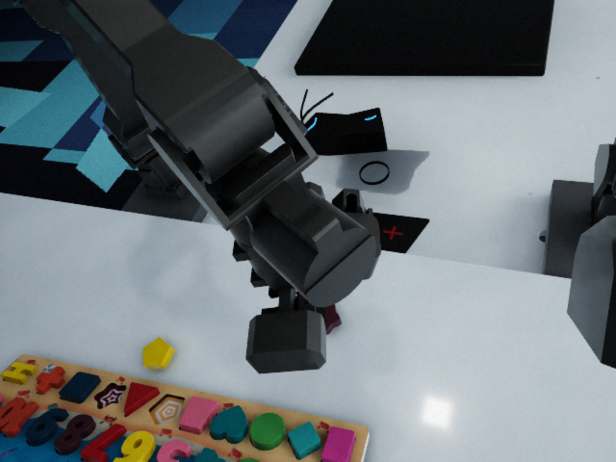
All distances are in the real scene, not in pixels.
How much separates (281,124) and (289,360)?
0.176 m

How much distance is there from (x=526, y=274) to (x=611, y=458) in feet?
0.579

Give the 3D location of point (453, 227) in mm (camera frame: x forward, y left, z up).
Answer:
(588, -187, 4)

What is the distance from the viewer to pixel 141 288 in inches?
23.60

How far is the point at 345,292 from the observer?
29.6 cm

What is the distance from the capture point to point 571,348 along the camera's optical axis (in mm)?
424

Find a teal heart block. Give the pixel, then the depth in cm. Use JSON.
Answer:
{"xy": [236, 428], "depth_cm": 42.7}

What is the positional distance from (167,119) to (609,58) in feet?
2.384

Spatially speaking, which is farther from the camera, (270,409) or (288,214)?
(270,409)

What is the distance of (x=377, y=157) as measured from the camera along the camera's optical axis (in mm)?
697

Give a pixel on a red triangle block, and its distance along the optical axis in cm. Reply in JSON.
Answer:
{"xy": [138, 392], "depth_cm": 48.1}

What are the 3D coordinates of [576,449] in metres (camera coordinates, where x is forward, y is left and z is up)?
(0.377, -0.221, -0.179)

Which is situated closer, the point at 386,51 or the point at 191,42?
the point at 191,42

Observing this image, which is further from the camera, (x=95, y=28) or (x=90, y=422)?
(x=90, y=422)

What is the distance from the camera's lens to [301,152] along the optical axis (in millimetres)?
297

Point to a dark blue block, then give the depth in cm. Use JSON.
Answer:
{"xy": [81, 384], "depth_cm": 50.2}

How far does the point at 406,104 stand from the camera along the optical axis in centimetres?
75.3

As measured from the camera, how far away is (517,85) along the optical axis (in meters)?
0.715

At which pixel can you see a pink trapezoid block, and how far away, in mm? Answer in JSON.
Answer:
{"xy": [194, 416], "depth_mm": 446}

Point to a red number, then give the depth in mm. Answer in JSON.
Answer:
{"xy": [93, 453], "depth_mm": 425}

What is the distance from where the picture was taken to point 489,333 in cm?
45.1

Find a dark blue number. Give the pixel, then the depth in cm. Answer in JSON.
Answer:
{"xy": [35, 434], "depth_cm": 45.3}

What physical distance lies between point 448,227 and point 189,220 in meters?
0.369
